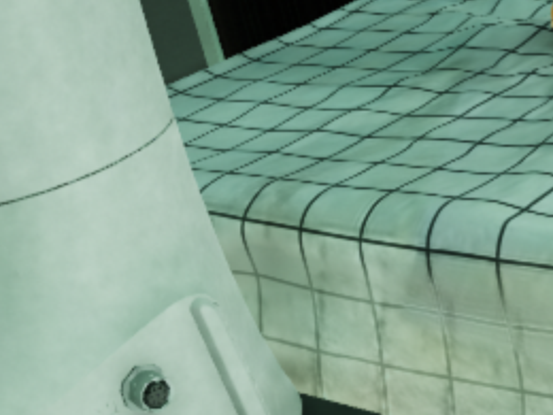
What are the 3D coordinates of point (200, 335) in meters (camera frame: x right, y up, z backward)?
(-0.027, -0.047, -0.564)

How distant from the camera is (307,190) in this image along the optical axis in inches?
34.38

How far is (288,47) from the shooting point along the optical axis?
1208mm

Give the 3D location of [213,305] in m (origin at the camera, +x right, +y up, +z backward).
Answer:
(-0.023, -0.036, -0.563)

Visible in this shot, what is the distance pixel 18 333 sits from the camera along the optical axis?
1.778 feet

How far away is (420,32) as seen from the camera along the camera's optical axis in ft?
3.792

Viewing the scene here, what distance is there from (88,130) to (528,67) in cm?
52.1

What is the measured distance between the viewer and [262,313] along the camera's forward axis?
0.909m

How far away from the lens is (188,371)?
0.564 metres

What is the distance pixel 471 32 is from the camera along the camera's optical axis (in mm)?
1088

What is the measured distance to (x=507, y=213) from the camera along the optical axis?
76.4cm

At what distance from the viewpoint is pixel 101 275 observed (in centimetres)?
55.1

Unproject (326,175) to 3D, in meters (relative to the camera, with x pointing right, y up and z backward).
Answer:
(0.030, 0.019, -0.893)
